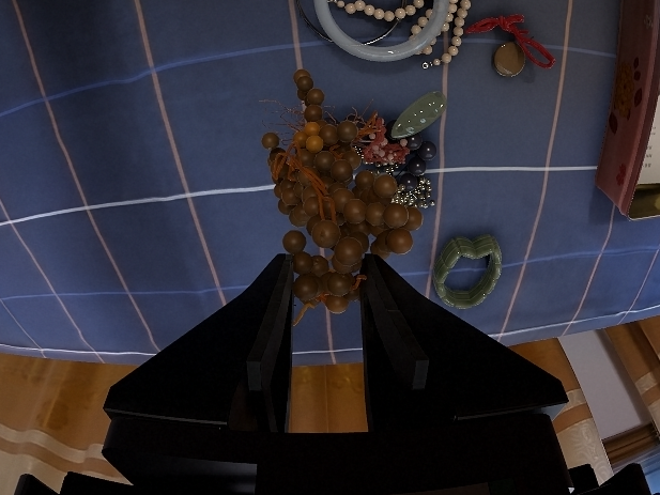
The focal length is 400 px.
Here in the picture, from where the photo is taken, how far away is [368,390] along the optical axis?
0.11 m

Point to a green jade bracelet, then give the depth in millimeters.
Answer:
[461,302], 344 millimeters

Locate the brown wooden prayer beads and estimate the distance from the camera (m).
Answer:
(356, 211), 0.124 m

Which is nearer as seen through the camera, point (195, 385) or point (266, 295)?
point (195, 385)

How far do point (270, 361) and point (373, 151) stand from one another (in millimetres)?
195

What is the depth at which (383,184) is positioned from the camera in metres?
0.12

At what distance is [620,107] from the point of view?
230mm

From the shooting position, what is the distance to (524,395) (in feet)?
0.18

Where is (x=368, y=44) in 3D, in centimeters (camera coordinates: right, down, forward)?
(2.4, -12.0, 21.5)

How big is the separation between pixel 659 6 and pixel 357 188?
0.23 metres

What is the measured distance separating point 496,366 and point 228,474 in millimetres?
46

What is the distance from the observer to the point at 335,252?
114 mm

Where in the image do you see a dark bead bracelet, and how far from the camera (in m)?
(425, 154), 0.255 m

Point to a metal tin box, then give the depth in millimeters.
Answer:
[637,84], 205 millimeters

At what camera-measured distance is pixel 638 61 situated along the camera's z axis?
0.20 m

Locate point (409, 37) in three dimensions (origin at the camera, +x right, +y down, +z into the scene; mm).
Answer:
(48, -124, 213)

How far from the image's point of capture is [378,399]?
107 millimetres

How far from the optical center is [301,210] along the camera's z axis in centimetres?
15.5

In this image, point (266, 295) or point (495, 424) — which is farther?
point (266, 295)

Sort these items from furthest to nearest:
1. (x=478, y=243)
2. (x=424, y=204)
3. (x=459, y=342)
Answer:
(x=478, y=243), (x=424, y=204), (x=459, y=342)

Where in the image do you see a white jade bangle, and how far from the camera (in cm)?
(324,13), 19.0 cm

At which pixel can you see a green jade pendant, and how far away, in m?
[418,113], 0.236 m
